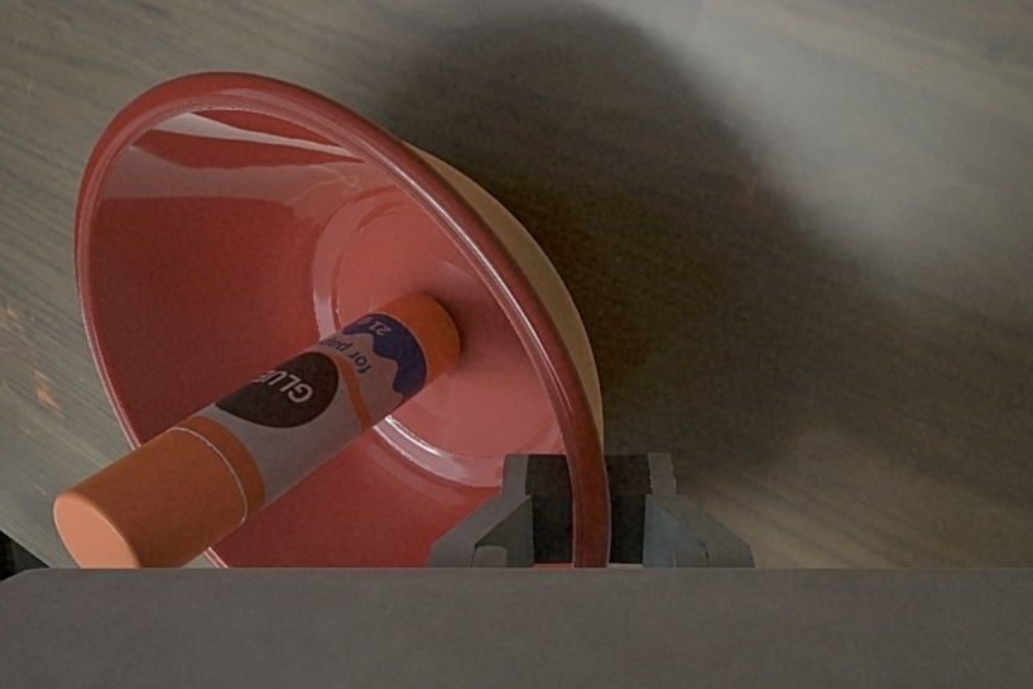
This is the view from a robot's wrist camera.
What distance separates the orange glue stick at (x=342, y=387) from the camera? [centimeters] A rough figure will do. 20 cm
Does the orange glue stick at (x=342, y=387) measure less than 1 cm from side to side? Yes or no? no
